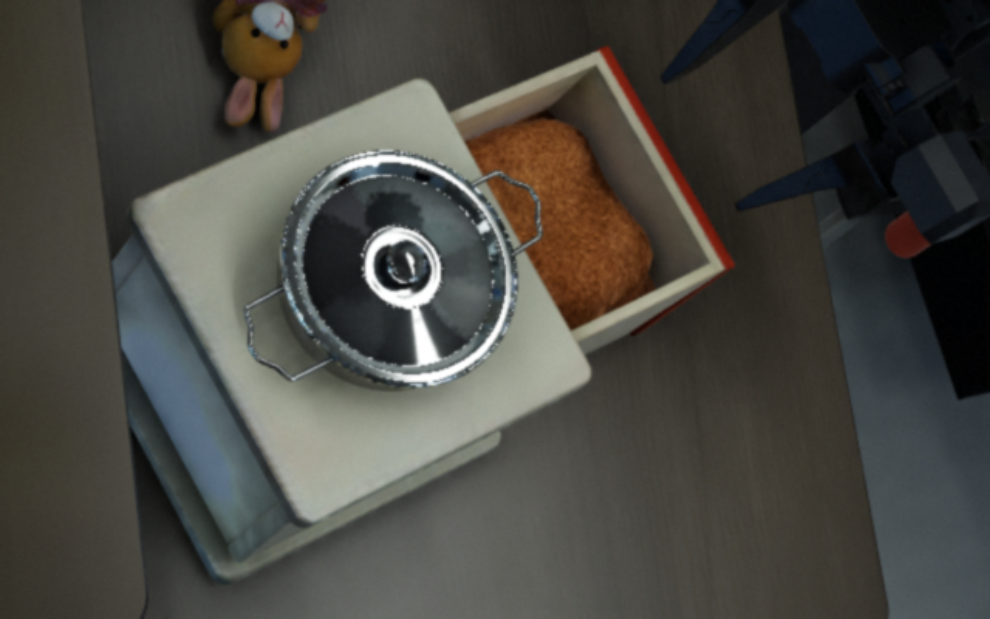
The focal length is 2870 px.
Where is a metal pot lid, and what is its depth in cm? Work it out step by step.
Position in the image: (365, 228)
Endpoints: (399, 153), (399, 385)
Size in the image = 385 - 153 = 232 px
Actual size ≈ 9.8 cm
Depth = focal length · actual size / size in the image = 2870 · 9.8 / 232 = 121.2 cm
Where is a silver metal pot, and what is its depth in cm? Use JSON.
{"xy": [290, 310], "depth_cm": 114.3}
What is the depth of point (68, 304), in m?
1.104
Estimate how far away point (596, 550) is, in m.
1.301
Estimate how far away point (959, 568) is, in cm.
221.4
